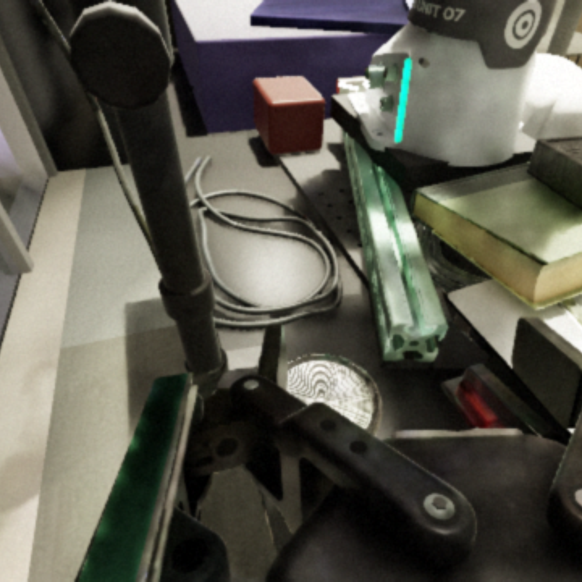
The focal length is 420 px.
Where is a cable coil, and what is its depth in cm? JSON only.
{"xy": [251, 311], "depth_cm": 33.6}
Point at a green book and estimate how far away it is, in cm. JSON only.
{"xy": [514, 240], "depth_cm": 28.0}
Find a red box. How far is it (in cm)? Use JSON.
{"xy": [291, 102], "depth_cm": 50.2}
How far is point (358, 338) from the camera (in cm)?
33.4
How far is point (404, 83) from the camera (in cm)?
39.2
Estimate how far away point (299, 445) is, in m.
0.088
